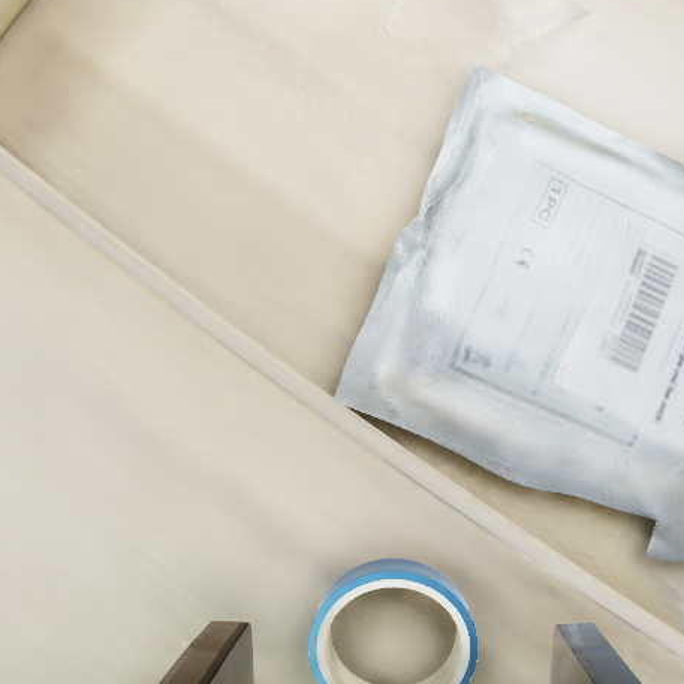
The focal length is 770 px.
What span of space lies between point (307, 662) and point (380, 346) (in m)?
0.157

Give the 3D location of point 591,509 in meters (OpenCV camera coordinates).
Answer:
(0.103, 0.071, 0.306)

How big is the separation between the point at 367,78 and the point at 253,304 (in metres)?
0.107

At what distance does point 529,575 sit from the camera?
15.9cm

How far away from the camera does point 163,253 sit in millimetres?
320

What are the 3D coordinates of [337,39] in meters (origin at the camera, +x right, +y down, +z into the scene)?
(-0.003, -0.131, 0.318)

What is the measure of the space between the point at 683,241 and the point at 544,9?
4.73 inches

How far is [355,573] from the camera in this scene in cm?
15.4

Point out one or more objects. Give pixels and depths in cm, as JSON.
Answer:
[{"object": "silver bag", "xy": [657, 321], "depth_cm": 29.3}]

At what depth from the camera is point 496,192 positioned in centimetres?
29.5

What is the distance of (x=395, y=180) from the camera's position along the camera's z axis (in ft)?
1.032

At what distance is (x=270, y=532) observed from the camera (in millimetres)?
163

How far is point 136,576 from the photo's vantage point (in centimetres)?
16.5

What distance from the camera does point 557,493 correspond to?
307 mm

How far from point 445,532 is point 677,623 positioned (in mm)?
206
